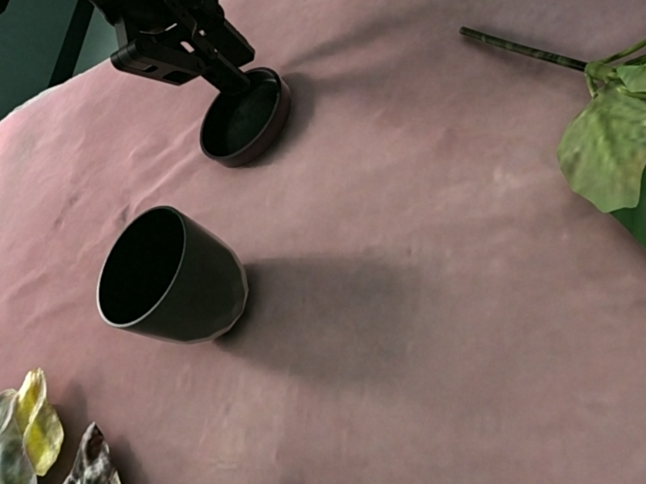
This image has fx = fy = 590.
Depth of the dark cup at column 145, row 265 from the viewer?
0.388 m
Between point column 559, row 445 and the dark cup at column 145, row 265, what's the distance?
0.271 m
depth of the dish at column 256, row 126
0.450 m
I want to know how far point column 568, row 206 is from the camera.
0.275 m
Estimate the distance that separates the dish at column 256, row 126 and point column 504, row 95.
0.195 m
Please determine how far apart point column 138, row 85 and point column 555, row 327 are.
0.499 m
